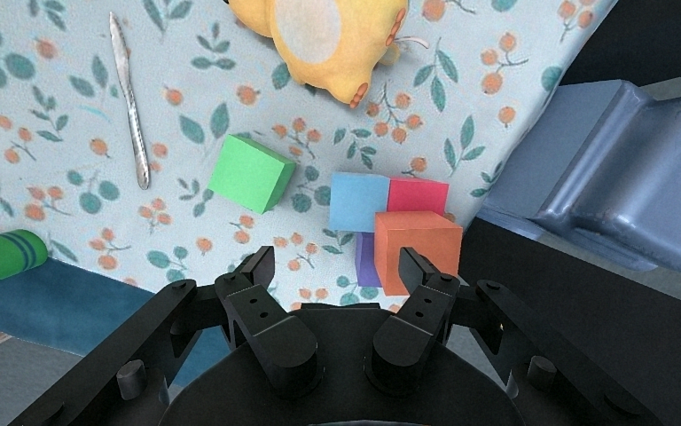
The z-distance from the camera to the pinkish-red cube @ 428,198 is 0.257 m.
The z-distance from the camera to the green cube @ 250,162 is 0.245 m.
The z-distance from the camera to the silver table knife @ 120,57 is 0.279 m.
